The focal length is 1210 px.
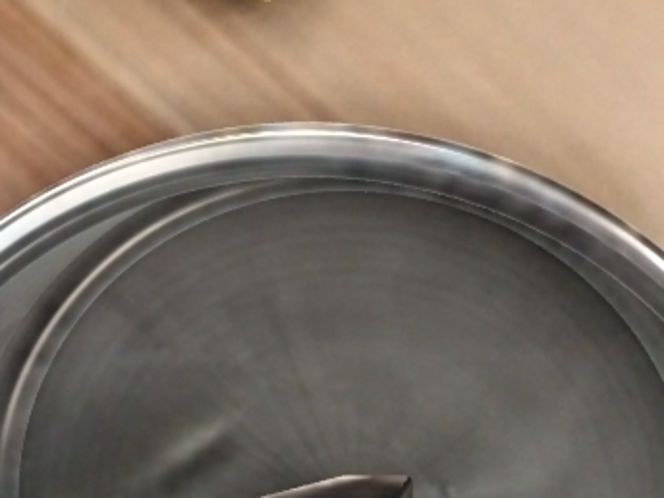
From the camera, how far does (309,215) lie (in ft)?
0.443

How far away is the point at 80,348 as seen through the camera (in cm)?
14.1

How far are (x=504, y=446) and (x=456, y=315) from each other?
16 millimetres

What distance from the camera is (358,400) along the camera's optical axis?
0.454ft

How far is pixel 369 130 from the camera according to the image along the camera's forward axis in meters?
0.105

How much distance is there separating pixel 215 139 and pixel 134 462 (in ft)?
0.170

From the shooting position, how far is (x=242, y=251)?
0.137 m

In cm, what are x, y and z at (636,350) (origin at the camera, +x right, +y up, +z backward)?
(3.4, -1.1, -13.3)

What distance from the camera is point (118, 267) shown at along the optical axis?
13.9 centimetres

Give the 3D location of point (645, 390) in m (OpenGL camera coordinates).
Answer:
(0.035, -0.016, -0.134)

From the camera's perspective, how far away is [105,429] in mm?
143

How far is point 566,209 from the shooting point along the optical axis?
103 millimetres

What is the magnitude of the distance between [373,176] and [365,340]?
0.036m

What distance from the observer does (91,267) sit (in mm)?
138

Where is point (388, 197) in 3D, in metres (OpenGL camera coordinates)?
(0.006, 0.006, -0.133)
